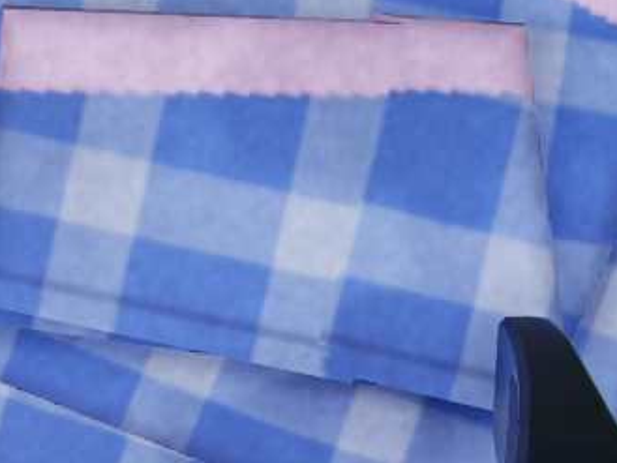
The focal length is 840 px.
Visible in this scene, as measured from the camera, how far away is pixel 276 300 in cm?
15.6

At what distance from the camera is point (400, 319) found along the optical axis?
0.515ft

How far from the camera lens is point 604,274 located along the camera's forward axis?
0.554 ft

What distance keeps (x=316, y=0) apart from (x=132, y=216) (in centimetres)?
5.4

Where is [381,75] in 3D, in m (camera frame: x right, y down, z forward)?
(0.014, -0.029, 0.157)

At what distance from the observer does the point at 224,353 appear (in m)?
0.16

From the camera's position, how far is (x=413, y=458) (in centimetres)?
17.3

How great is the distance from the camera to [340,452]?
0.565ft

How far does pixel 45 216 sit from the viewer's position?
0.15 m

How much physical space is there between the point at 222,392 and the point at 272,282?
0.03m

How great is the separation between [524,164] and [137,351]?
0.09 metres

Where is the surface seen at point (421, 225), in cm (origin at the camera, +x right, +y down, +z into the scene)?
(2.1, -0.1, 15.7)

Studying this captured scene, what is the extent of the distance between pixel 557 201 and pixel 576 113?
1.8 cm

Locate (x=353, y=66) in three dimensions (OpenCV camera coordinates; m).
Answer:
(0.008, -0.031, 0.157)

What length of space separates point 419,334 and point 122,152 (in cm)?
6.5

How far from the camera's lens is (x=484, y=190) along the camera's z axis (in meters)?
0.16

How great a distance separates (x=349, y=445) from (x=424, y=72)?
0.251 feet

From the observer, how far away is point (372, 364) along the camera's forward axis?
0.516ft
